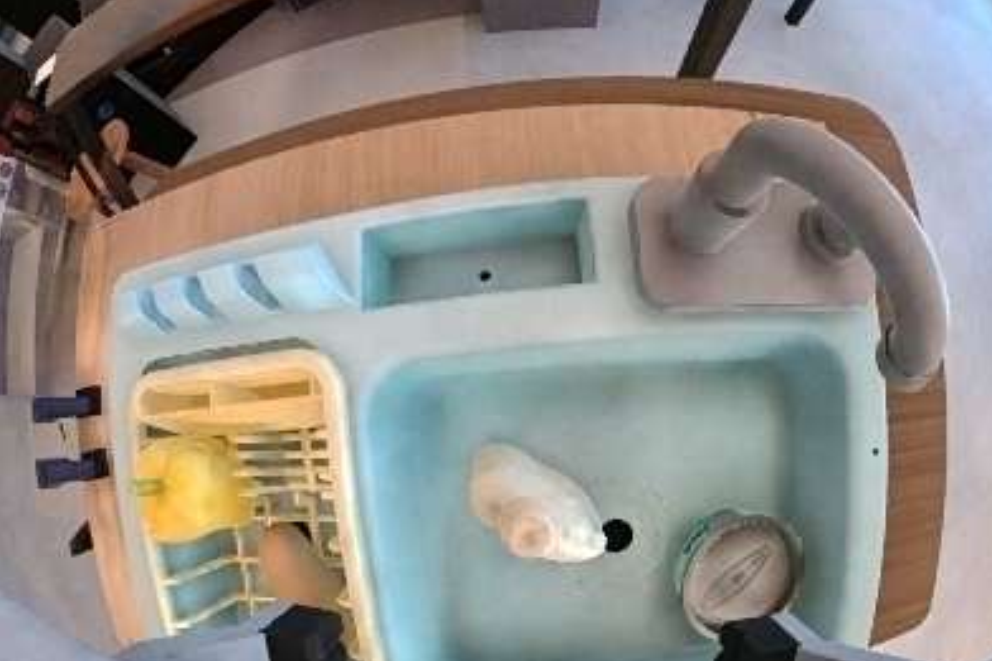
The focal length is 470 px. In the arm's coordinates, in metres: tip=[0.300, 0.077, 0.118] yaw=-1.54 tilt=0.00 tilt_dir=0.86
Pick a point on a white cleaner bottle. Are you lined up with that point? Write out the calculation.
White cleaner bottle: pixel (517, 500)
Spot straight below the gripper: (534, 553)
Gap right in the picture ~ -0.006 m
Gap up in the picture ~ 0.020 m
Picture right, in the arm's axes = (cos(yaw), sin(yaw)) = (cos(-1.54), sin(-1.54)) = (0.031, -1.000)
Picture up, in the arm's axes = (-sin(yaw), cos(yaw)) = (1.000, 0.031)
Move = gap right * picture right + gap up * picture up = -0.006 * (0.031, -1.000) + 0.020 * (1.000, 0.031) = (0.020, 0.007) m
Target = tip + move = (0.300, 0.077) + (0.020, 0.007) = (0.320, 0.084) m
Distance to move = sqrt(0.020**2 + 0.007**2) = 0.021 m
Lined up (within 0.02 m)? 0.021 >= 0.02, so no
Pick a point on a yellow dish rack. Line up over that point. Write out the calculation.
Yellow dish rack: pixel (231, 386)
Spot straight below the gripper: (534, 553)
Gap right in the picture ~ -0.143 m
Gap up in the picture ~ 0.055 m
Picture right, in the arm's axes = (cos(yaw), sin(yaw)) = (cos(-1.54), sin(-1.54)) = (0.031, -1.000)
Picture up, in the arm's axes = (-sin(yaw), cos(yaw)) = (1.000, 0.031)
Move = gap right * picture right + gap up * picture up = -0.143 * (0.031, -1.000) + 0.055 * (1.000, 0.031) = (0.051, 0.145) m
Target = tip + move = (0.300, 0.077) + (0.051, 0.145) = (0.351, 0.222) m
Distance to move = sqrt(0.051**2 + 0.145**2) = 0.154 m
Already lined up (within 0.02 m)? 0.154 >= 0.02, so no
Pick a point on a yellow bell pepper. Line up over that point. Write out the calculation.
Yellow bell pepper: pixel (188, 469)
Spot straight below the gripper: (534, 553)
Gap right in the picture ~ -0.146 m
Gap up in the picture ~ 0.019 m
Picture right, in the arm's axes = (cos(yaw), sin(yaw)) = (cos(-1.54), sin(-1.54)) = (0.031, -1.000)
Picture up, in the arm's axes = (-sin(yaw), cos(yaw)) = (1.000, 0.031)
Move = gap right * picture right + gap up * picture up = -0.146 * (0.031, -1.000) + 0.019 * (1.000, 0.031) = (0.014, 0.147) m
Target = tip + move = (0.300, 0.077) + (0.014, 0.147) = (0.314, 0.224) m
Distance to move = sqrt(0.014**2 + 0.147**2) = 0.148 m
Already lined up (within 0.02 m)? 0.148 >= 0.02, so no
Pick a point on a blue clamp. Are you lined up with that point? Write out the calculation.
Blue clamp: pixel (64, 474)
Spot straight below the gripper: (534, 553)
Gap right in the picture ~ -0.369 m
Gap up in the picture ~ -0.016 m, ignoring height (the point only appears above the landing spot because of the viewpoint)
Picture right, in the arm's axes = (cos(yaw), sin(yaw)) = (cos(-1.54), sin(-1.54)) = (0.031, -1.000)
Picture up, in the arm's axes = (-sin(yaw), cos(yaw)) = (1.000, 0.031)
Move = gap right * picture right + gap up * picture up = -0.369 * (0.031, -1.000) + (-0.016) * (1.000, 0.031) = (-0.027, 0.369) m
Target = tip + move = (0.300, 0.077) + (-0.027, 0.369) = (0.273, 0.446) m
Distance to move = sqrt((-0.027)**2 + 0.369**2) = 0.370 m
Lined up (within 0.02 m)? 0.370 >= 0.02, so no
